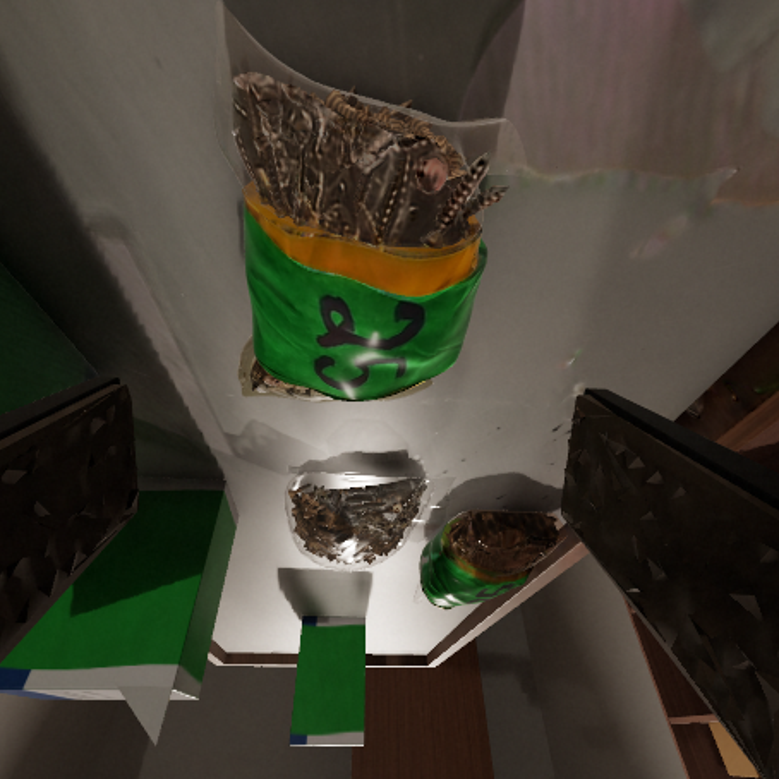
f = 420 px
* **width of the green carton near 340,692 in scene:** 0.090 meters.
